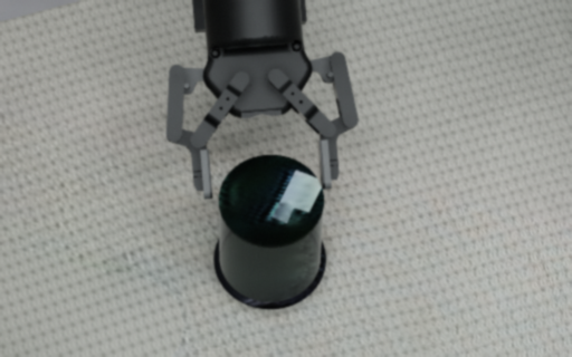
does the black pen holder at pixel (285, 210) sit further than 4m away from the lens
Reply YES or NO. NO
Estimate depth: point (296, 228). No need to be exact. Around 1.5m.
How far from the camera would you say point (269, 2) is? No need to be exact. About 1.5m.
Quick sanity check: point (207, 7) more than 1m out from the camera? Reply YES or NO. YES
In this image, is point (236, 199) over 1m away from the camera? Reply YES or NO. YES
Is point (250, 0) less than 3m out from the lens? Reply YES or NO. YES
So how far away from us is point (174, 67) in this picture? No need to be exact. Depth: 1.5m.
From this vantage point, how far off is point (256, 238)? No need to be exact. Around 1.5m.
